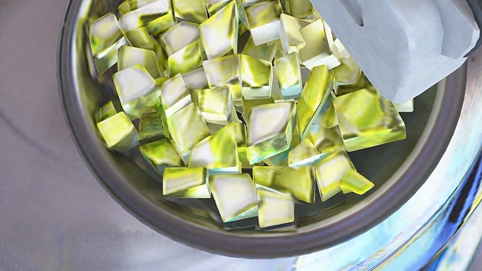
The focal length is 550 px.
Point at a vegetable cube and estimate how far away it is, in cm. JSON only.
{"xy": [269, 207], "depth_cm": 30.7}
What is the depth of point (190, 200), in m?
0.34
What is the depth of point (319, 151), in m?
0.32
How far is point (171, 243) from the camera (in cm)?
39.0
